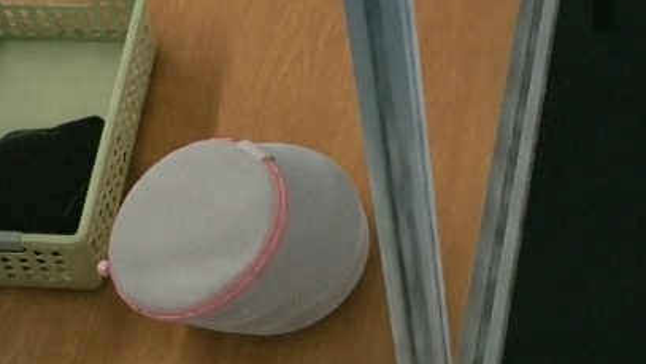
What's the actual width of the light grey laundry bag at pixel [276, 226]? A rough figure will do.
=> The width of the light grey laundry bag at pixel [276, 226] is 0.2 m.
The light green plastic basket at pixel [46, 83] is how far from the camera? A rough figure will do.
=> From where the picture was taken, the light green plastic basket at pixel [46, 83] is about 1.7 m away.
